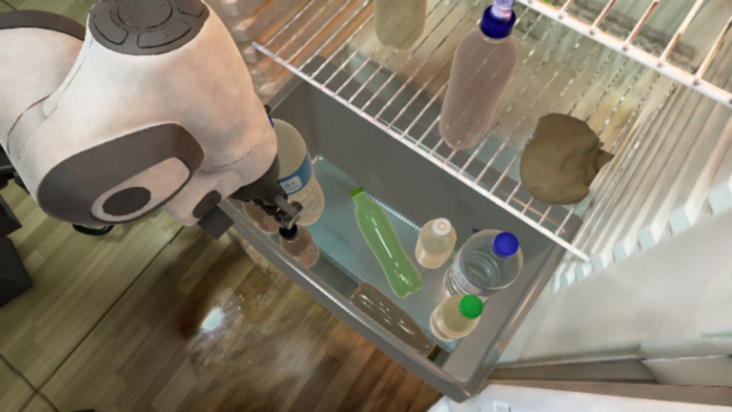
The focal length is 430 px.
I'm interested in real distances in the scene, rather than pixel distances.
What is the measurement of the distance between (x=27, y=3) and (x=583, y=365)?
1651 mm

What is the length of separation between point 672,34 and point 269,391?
905 mm

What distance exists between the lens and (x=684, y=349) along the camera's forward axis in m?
0.25

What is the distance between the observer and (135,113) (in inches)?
10.87

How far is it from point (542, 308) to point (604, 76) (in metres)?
0.42

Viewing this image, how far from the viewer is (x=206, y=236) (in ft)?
3.18

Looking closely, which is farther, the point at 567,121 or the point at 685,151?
the point at 567,121

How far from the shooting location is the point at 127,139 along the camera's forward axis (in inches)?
11.01

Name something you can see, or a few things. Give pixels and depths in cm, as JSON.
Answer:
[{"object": "white wire shelf", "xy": [582, 257], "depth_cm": 47.4}, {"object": "purple cap bottle", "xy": [477, 78], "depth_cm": 39.2}, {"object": "blue cap water bottle", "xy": [471, 267], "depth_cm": 57.0}, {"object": "green bottle", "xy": [404, 280], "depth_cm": 75.5}]

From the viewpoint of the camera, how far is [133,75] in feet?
0.85

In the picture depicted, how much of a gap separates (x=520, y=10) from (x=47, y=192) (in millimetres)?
718

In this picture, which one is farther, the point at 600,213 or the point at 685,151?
the point at 600,213

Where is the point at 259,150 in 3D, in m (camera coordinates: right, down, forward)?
(-0.096, -0.051, 0.386)

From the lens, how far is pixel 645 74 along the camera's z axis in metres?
0.67

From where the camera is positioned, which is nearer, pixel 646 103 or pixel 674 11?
pixel 674 11

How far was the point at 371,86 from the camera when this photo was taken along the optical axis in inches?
33.52

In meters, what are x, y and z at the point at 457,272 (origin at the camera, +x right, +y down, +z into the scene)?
(0.135, 0.098, 0.629)

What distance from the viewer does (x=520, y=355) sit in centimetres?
52.7
